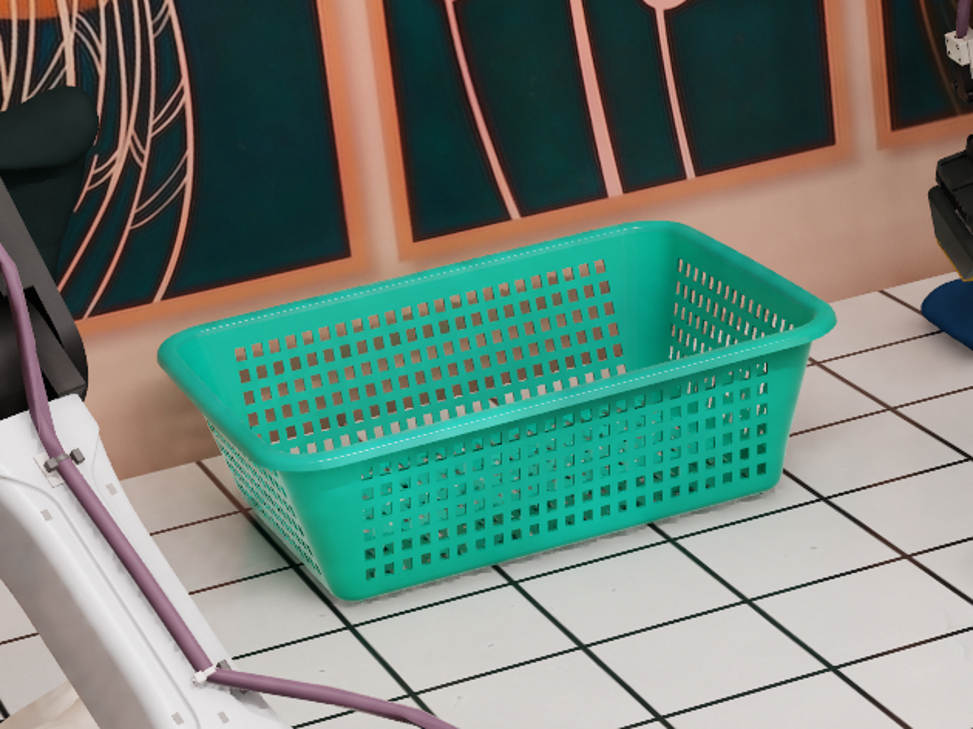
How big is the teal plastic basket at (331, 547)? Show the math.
Real size ≈ 36.2 cm
Edge pixels: (231, 474), (832, 329)
Size in the image = sqrt((832 - 231)^2 + (474 - 329)^2) = 618 px
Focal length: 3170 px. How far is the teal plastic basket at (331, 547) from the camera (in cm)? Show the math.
Depth = focal length * real size / size in the image = 3170 * 36.2 / 618 = 185.7 cm
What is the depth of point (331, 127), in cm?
202.6
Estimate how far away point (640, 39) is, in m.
2.083
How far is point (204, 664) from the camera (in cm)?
127.6
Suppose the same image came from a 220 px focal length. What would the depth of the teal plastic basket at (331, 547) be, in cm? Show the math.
Depth = focal length * real size / size in the image = 220 * 36.2 / 618 = 12.9 cm
